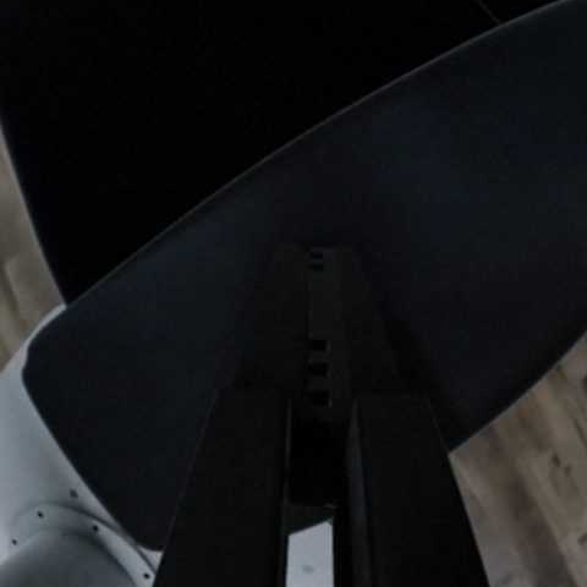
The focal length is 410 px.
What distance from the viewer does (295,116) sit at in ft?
0.92

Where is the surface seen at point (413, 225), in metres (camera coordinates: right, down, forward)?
(0.026, -0.015, 0.085)

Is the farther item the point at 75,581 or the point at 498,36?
the point at 75,581

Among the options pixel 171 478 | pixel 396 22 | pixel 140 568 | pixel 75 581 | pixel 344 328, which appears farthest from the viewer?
pixel 140 568

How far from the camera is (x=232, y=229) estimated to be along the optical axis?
0.09 meters

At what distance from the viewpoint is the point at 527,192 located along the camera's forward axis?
8.6 cm

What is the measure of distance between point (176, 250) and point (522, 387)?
0.08m

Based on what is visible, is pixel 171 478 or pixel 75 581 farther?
pixel 75 581

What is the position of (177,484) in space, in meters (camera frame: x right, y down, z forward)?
(-0.025, 0.041, 0.079)

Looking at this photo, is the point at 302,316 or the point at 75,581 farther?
the point at 75,581

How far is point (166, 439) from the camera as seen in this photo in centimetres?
8.0

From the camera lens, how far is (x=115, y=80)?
0.988 ft

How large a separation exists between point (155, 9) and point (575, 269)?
400 millimetres

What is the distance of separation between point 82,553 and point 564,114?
563 millimetres

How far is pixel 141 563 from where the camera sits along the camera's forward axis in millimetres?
400

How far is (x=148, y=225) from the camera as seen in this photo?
10.92 inches

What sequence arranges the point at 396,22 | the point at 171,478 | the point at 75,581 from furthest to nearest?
the point at 75,581, the point at 396,22, the point at 171,478

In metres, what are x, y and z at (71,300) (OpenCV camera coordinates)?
(-0.169, 0.006, 0.278)

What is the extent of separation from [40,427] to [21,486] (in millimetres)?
103

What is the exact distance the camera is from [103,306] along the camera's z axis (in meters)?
0.08

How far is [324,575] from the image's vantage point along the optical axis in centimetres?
40.5

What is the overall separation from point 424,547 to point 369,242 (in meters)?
0.07
